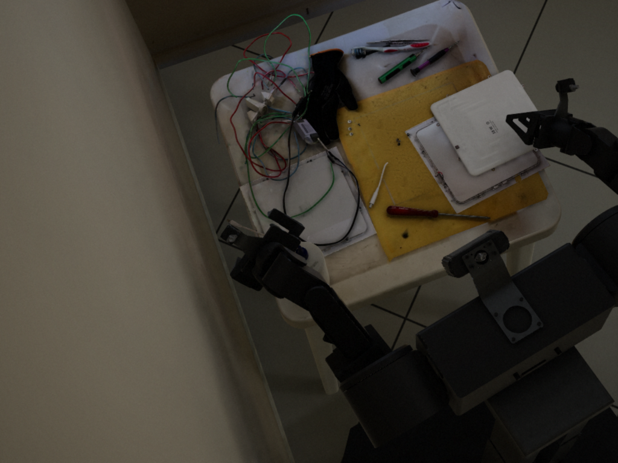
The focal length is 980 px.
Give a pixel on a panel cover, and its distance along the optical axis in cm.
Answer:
(469, 110), 207.7 cm

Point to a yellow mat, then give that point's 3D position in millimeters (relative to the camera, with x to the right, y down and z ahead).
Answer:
(373, 137), at (138, -200, 2090)

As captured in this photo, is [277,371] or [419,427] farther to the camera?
[277,371]

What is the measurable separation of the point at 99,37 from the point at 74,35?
0.327m

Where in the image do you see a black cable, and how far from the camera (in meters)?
(299,106), 2.108 meters

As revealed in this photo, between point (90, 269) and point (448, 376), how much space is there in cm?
63.3

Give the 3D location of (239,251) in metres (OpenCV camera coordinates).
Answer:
(-0.197, 0.058, 2.808)

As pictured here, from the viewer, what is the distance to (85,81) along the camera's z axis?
1.313 m

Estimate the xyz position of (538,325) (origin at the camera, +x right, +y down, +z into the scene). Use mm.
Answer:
(318, 130, 1364)

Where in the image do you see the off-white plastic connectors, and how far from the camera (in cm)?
(258, 108), 211.5 cm

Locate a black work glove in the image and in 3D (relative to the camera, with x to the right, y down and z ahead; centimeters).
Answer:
[326, 59], at (3.9, -37.5, 214.8)

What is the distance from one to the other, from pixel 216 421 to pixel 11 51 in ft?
2.133

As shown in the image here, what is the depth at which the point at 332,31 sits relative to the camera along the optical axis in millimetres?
3057

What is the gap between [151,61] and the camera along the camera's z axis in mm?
2926

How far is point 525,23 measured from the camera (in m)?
2.992

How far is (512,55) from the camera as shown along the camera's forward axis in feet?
9.691

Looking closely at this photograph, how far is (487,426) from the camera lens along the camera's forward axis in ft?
7.571

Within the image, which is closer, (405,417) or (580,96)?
(405,417)

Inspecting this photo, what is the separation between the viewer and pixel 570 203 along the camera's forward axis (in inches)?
108.37

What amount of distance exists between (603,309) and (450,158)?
734 millimetres

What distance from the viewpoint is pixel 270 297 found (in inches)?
108.04

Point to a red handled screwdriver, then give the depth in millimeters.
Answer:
(408, 211), 1997 millimeters
